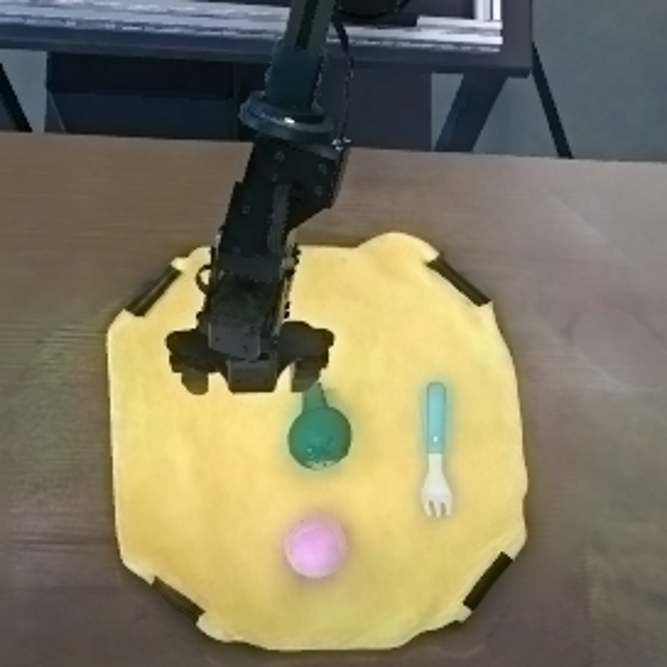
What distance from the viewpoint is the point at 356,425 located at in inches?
40.31

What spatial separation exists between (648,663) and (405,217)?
0.378 m

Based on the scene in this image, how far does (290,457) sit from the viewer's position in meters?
1.017

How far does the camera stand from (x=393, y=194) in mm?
1061

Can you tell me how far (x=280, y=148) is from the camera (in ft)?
2.393

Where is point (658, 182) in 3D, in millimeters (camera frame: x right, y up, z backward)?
(256, 119, -1075)

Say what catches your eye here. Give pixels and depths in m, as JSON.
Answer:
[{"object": "fork", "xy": [437, 489], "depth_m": 1.008}, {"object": "pink rounded toy", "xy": [317, 552], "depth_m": 0.966}]

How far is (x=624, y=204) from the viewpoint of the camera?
1.070 m

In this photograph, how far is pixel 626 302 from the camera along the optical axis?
1.055 metres

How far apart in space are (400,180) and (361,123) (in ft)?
2.044

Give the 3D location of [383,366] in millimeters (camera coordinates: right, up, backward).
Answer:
(38, -25, -1033)

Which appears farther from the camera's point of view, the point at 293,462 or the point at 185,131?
the point at 185,131

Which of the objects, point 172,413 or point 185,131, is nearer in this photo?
point 172,413

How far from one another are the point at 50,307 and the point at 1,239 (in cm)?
6.2

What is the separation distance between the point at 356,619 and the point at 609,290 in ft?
1.022

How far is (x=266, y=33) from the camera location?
1061 mm

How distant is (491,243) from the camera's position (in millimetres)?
1058

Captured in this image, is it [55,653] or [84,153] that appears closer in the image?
[55,653]
